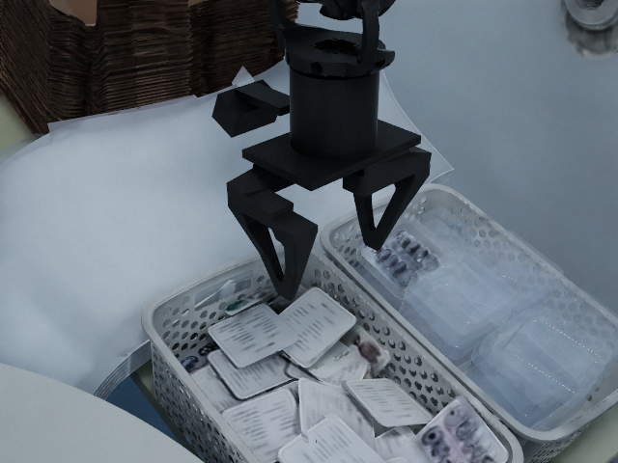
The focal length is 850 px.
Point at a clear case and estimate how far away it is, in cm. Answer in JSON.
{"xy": [508, 284], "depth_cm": 71.6}
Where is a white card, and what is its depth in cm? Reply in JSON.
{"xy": [310, 328], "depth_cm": 76.0}
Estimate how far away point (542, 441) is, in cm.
67.1
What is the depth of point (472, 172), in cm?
169.6
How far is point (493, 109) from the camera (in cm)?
160.5
